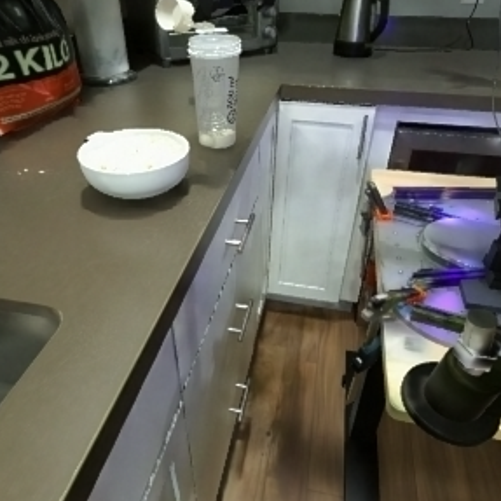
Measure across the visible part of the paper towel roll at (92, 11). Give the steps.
Physical size ≈ 12.8 cm
Edges: (71, 16), (120, 6)
Size in the image = √((120 - 71)² + (16 - 6)²) = 50 px
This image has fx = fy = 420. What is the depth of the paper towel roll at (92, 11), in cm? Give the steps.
Depth = focal length · physical size / size in the image = 420 · 12.8 / 50 = 107.5 cm
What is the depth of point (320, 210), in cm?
139.9
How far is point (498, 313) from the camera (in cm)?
61.3
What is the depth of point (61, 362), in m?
0.39
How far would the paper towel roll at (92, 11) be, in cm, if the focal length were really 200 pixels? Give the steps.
Depth = focal length · physical size / size in the image = 200 · 12.8 / 50 = 51.2 cm
